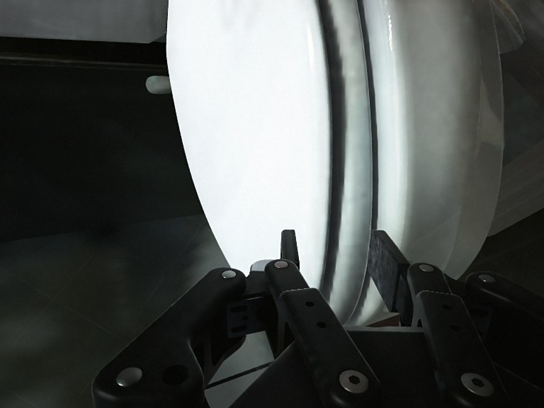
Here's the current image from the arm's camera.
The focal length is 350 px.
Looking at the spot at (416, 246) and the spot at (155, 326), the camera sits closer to the spot at (155, 326).
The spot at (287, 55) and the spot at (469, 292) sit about 153 mm from each other.
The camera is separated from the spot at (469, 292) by 118 mm.
